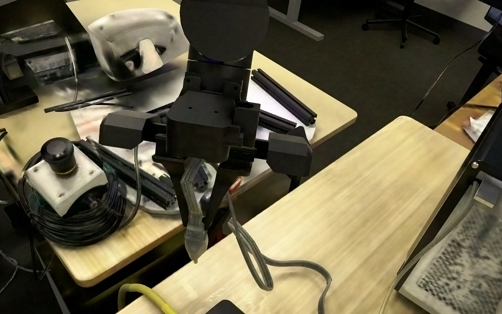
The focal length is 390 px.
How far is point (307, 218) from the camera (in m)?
0.64
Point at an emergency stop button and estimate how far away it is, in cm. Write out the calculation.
Position in the image: (75, 179)
Endpoints: (40, 152), (95, 207)
Span in the image = sqrt((95 - 40)**2 + (207 - 152)**2) = 78 px
Real span ~ 11.0 cm
Distance = focal length * real span / span in the image = 390 * 11.0 / 78 = 55.0 cm
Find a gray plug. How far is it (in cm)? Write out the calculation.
Position in the image: (198, 237)
Endpoints: (184, 242), (208, 240)
Span in the image = sqrt((208 - 184)**2 + (242 - 240)**2) = 24 px
Real span ~ 2.4 cm
Distance = focal length * real span / span in the image = 390 * 2.4 / 24 = 39.0 cm
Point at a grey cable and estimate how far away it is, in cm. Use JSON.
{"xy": [259, 258], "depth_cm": 47.6}
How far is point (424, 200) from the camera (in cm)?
70.2
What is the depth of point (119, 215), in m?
0.61
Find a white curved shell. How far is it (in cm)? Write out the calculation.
Position in the image: (150, 42)
Endpoints: (97, 58), (178, 20)
Span in the image = sqrt((178 - 97)**2 + (58 - 20)**2) = 89 px
Real span ~ 18.8 cm
Distance = focal length * real span / span in the image = 390 * 18.8 / 89 = 82.4 cm
